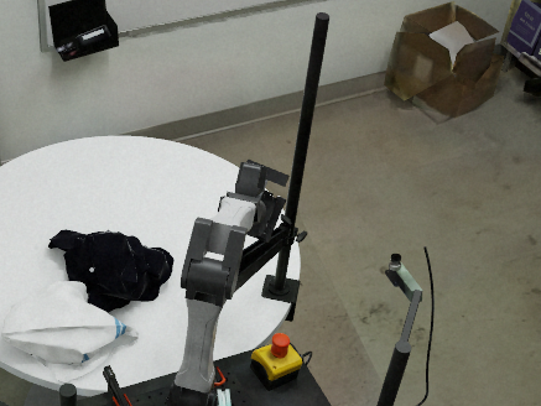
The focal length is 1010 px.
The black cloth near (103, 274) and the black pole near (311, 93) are 0.67 m apart.
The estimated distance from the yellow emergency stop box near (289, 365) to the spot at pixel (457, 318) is 1.48 m.
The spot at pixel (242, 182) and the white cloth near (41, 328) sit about 0.58 m from each other.
